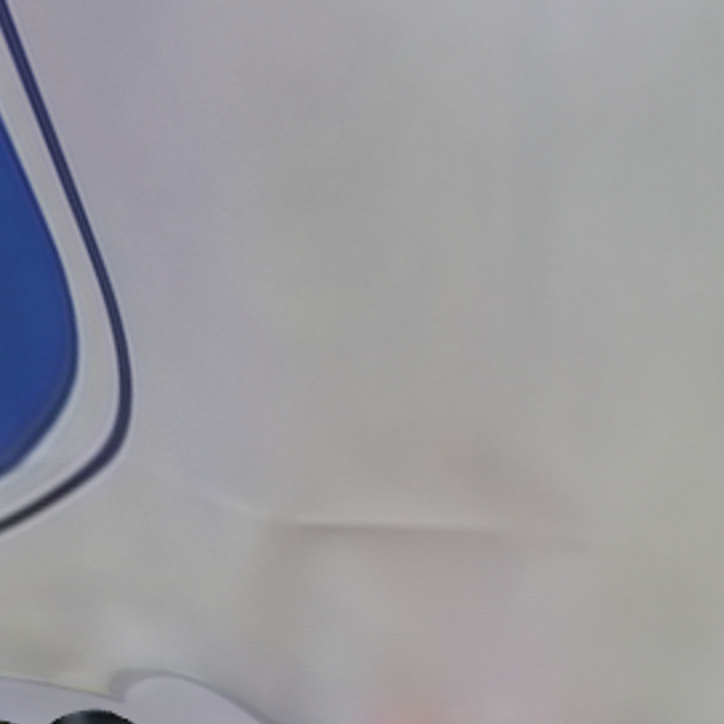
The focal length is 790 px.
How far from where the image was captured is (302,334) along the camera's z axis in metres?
0.228

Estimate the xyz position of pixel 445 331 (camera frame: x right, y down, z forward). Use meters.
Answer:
(0.024, -0.007, 0.210)

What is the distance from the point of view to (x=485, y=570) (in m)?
0.244

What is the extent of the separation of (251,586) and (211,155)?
0.465 feet

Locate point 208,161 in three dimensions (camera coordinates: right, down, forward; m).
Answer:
(-0.036, -0.049, 0.213)

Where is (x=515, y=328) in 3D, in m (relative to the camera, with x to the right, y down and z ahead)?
(0.041, -0.008, 0.204)

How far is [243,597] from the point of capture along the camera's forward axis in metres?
0.275

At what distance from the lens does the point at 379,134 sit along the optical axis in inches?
7.46

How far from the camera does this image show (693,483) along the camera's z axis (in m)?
0.222

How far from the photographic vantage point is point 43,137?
0.234m

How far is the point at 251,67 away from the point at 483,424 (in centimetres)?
10.7

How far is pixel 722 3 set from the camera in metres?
0.160

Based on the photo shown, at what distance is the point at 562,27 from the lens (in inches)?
6.50

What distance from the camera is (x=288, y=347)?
0.231 meters
